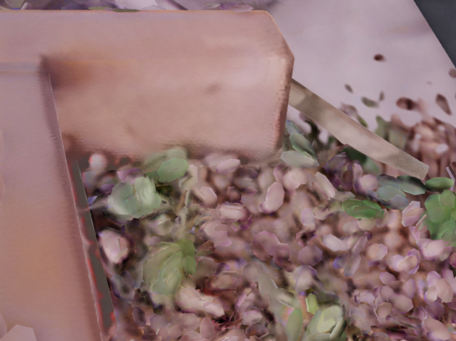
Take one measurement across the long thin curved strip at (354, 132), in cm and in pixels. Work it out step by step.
Physical span ≈ 2.0 cm
Opposite edges: (347, 144), (360, 124)
Apparent span = √((360 - 347)² + (144 - 124)²) = 24 px
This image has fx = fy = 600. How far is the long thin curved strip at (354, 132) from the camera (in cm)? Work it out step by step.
Distance = focal length × physical span / apparent span = 600 × 2.0 / 24 = 50.0 cm
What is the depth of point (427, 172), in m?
0.508
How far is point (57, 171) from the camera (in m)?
0.312
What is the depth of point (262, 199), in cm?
48.3
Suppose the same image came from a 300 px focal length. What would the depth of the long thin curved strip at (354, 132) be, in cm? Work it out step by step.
Distance = focal length × physical span / apparent span = 300 × 2.0 / 24 = 25.0 cm
